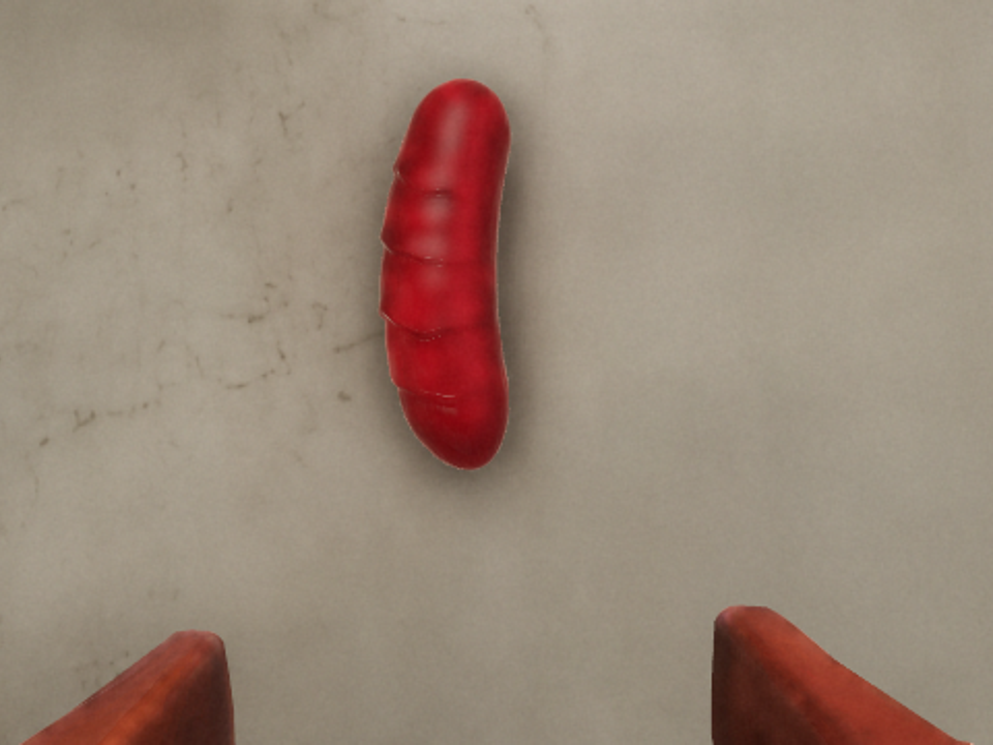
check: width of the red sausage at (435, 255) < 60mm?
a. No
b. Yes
b.
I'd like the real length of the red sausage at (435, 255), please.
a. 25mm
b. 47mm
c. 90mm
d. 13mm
c.
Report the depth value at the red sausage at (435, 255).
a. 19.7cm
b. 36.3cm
a.
